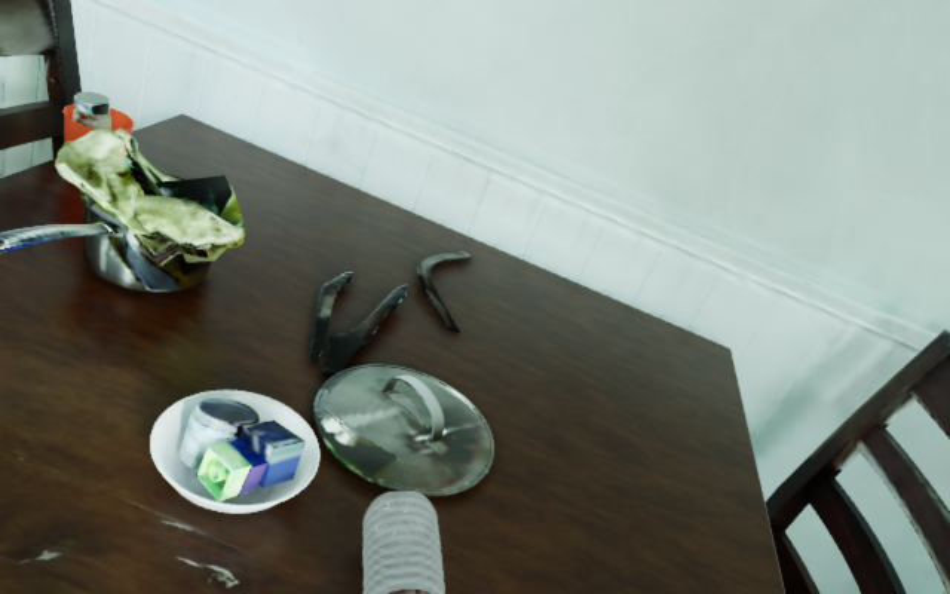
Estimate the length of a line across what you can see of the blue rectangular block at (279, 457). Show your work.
Actual size: about 5.6 cm
Endpoints: (264, 421), (289, 480)
Size in pixels = sqrt((289 - 264)^2 + (480 - 421)^2) = 64 px
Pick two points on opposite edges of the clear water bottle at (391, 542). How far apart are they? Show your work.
Actual size: about 6.1 cm
Endpoints: (362, 542), (440, 542)
Size in pixels = 440 - 362 = 78 px
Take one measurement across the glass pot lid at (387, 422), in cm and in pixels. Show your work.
Actual size: about 18.8 cm
Endpoints: (320, 388), (487, 472)
Size in pixels = sqrt((487 - 320)^2 + (472 - 388)^2) = 187 px
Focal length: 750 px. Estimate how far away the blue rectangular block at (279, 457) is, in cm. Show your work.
Depth = focal length * actual size / size in pixels = 750 * 5.6 / 64 = 65.6 cm
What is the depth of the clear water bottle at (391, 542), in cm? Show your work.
Depth = focal length * actual size / size in pixels = 750 * 6.1 / 78 = 58.7 cm
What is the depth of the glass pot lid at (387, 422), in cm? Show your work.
Depth = focal length * actual size / size in pixels = 750 * 18.8 / 187 = 75.4 cm
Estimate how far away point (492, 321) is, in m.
1.026
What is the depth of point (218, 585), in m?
0.547
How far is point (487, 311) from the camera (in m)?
1.046
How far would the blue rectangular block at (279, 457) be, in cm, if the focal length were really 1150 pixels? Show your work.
Depth = focal length * actual size / size in pixels = 1150 * 5.6 / 64 = 100.6 cm
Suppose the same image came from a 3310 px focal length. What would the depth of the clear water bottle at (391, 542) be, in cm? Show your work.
Depth = focal length * actual size / size in pixels = 3310 * 6.1 / 78 = 258.9 cm
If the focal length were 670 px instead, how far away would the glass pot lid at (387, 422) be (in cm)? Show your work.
Depth = focal length * actual size / size in pixels = 670 * 18.8 / 187 = 67.4 cm
